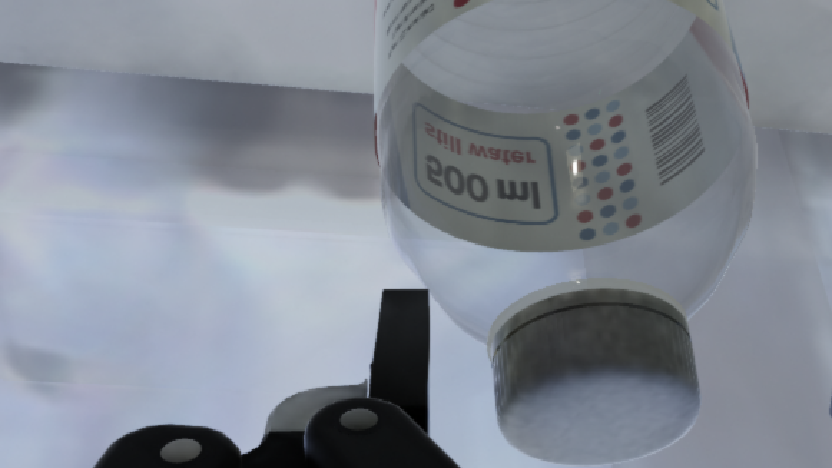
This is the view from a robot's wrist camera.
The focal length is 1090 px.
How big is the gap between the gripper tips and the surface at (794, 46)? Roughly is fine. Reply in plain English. The Euclidean distance from the gripper fingertips to the surface at (794, 46) is 0.22 meters.
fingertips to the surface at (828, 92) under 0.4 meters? Yep.
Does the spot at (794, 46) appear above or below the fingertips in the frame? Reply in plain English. In the frame, the spot at (794, 46) is above the fingertips.
